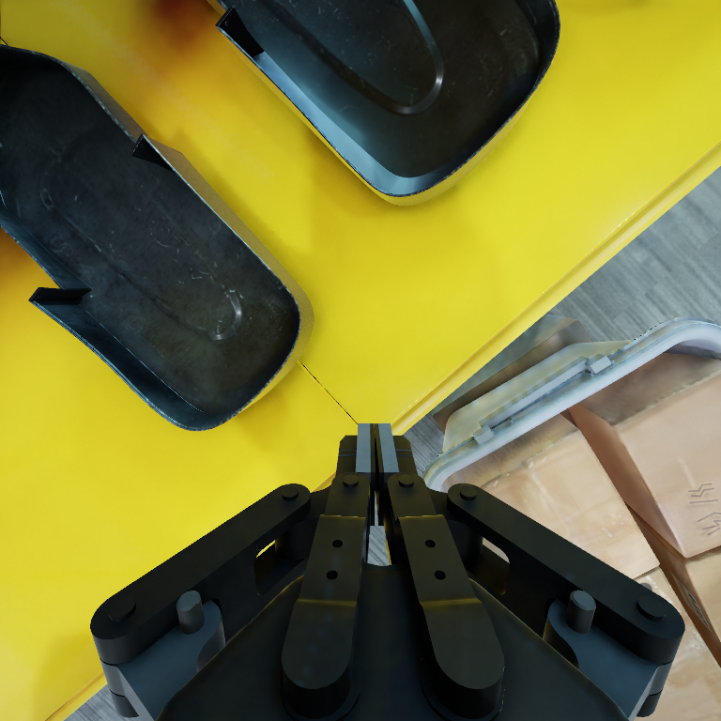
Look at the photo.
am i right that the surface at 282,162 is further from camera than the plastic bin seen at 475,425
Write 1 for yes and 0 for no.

0

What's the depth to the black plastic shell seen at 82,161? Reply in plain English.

Along the camera's viewing axis, the black plastic shell seen at 82,161 is 0.301 m out.

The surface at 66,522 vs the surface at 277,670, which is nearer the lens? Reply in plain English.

For the surface at 66,522 versus the surface at 277,670, closer to the camera is the surface at 277,670.

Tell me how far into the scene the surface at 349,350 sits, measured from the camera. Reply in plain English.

In this image, the depth of the surface at 349,350 is roughly 0.308 m.

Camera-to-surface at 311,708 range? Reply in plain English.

Seen from the camera, the surface at 311,708 lies at a depth of 0.066 m.

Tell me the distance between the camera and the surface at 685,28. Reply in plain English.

The surface at 685,28 appears at a camera distance of 0.250 m.

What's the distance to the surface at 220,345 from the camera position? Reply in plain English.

The distance from the camera to the surface at 220,345 is 0.317 m.

